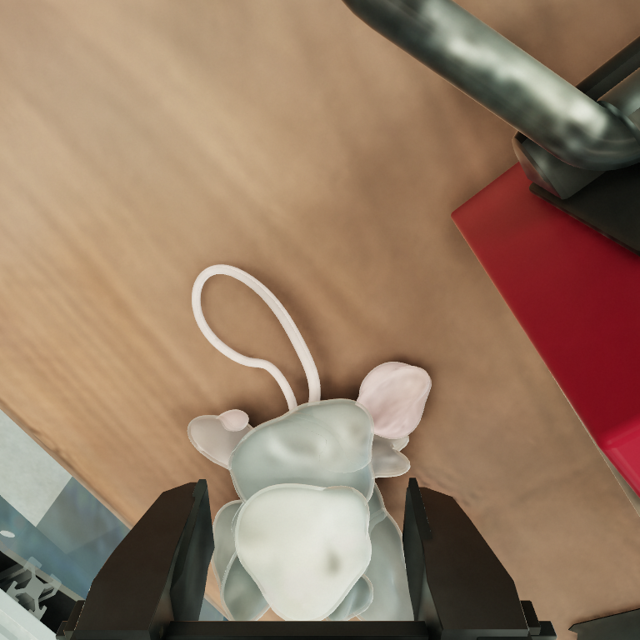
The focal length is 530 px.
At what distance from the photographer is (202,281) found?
131 millimetres

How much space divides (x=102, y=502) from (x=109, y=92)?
0.414 ft

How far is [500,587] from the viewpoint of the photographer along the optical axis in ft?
0.34

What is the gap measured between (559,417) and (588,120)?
9.6cm

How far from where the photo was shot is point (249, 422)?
15.2 centimetres

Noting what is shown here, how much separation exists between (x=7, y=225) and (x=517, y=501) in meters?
0.16

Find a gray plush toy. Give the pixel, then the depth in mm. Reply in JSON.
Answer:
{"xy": [342, 560], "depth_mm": 120}

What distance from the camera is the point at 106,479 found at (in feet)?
0.54

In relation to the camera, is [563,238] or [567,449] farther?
[567,449]

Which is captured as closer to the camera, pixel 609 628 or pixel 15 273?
pixel 15 273

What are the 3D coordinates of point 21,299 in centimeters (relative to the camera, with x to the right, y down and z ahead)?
(-7.9, -0.5, 14.0)

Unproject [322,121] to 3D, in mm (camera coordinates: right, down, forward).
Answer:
(1, -43, 116)

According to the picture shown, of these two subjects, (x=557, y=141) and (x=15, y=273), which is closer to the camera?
(x=557, y=141)

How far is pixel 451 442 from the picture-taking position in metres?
0.15

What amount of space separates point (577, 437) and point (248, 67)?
0.13 metres

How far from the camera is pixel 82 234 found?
13.1 cm

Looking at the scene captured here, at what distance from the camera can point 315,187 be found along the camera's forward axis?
0.400 ft

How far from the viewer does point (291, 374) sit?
0.14 meters
